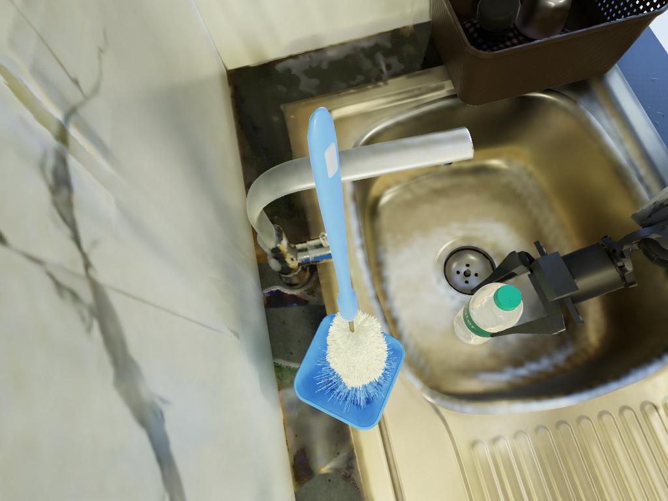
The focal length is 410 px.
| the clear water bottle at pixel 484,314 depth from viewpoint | 0.484 m. |
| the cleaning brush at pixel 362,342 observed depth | 0.268 m. |
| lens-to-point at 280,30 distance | 0.587 m. |
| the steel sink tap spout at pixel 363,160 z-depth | 0.286 m. |
